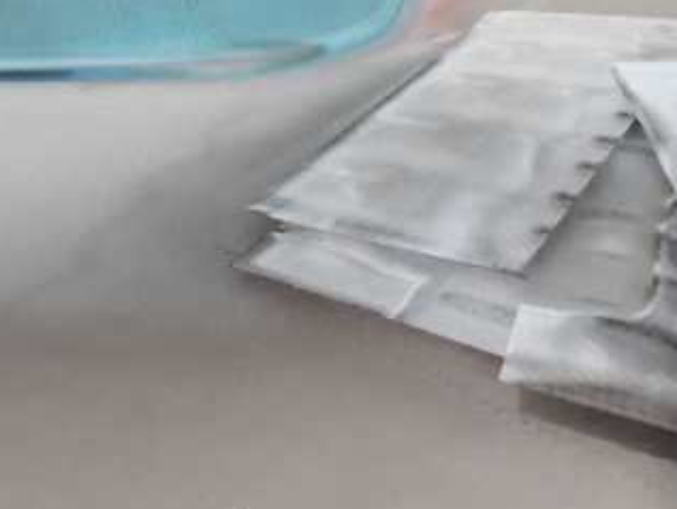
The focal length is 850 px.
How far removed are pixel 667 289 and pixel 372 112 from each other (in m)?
0.083

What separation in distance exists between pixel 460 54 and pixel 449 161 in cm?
6.2

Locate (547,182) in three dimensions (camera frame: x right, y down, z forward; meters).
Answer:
(0.036, -0.012, 0.143)

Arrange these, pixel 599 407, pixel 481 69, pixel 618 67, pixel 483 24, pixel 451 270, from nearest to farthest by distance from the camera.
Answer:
pixel 599 407
pixel 451 270
pixel 618 67
pixel 481 69
pixel 483 24

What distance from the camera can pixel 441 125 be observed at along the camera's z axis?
0.170m

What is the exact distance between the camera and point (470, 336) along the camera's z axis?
0.117 meters

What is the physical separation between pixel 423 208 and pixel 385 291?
20 mm

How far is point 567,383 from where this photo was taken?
103 millimetres

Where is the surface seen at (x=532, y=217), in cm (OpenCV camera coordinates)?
(3.1, -0.6, 13.4)

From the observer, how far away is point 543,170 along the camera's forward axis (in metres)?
0.146

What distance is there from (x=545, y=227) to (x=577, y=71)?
7.1cm

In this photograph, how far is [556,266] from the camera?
0.411ft

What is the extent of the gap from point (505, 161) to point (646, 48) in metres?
0.060

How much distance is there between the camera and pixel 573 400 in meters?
0.101

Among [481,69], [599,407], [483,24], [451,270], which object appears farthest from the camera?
[483,24]

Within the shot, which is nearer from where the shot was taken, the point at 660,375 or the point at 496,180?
the point at 660,375

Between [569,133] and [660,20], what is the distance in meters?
0.075

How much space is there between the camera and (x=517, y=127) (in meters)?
0.165

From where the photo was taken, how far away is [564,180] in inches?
5.62

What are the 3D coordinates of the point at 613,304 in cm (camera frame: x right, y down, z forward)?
(3.8, 0.7, 11.5)

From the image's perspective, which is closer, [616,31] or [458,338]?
[458,338]

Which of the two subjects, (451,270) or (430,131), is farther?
(430,131)

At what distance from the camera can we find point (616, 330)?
10.8 centimetres
